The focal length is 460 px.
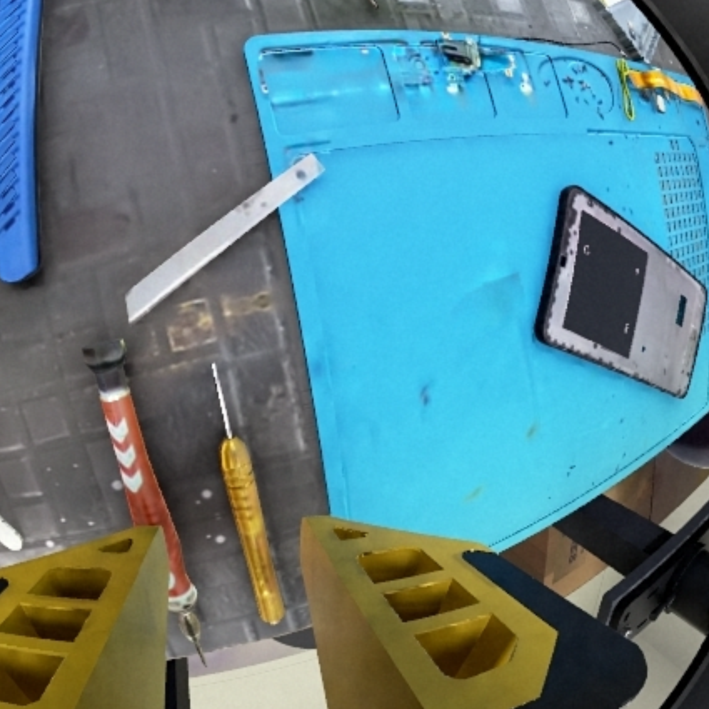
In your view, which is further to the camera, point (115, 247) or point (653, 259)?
point (653, 259)

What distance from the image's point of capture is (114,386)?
0.419 feet

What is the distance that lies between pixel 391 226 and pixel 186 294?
77 mm

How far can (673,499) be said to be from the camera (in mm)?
928

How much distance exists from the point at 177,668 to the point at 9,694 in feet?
1.211

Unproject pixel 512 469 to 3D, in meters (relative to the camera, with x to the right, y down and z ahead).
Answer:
(0.078, 0.055, 0.208)

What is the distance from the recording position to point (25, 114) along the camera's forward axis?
10.3cm

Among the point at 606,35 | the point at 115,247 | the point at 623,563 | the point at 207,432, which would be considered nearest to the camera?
the point at 115,247

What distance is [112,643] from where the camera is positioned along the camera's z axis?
0.143ft

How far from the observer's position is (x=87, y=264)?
12.9cm

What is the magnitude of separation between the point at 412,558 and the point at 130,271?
12.1 cm

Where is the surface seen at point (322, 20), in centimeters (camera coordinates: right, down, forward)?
(-0.5, -12.6, 14.2)

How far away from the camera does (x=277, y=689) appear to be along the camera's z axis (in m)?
1.252

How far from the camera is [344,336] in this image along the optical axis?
6.43 inches

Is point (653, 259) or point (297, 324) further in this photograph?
point (653, 259)

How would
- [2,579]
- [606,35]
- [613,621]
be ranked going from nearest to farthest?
[2,579], [606,35], [613,621]

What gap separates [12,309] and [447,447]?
0.176 m

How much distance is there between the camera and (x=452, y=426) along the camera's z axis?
0.189m

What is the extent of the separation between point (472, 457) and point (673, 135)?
23.9 cm

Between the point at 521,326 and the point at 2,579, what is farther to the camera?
the point at 521,326

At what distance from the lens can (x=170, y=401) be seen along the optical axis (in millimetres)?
147

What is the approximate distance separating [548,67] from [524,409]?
0.162 metres

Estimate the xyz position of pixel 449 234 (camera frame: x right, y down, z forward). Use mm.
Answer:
(38, -45, 173)
